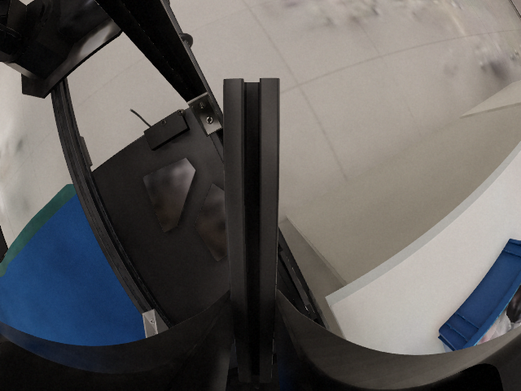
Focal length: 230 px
How distant is the plate located at (168, 186) from the gripper fingertips? Round it. Write numbers in words.
Six inches
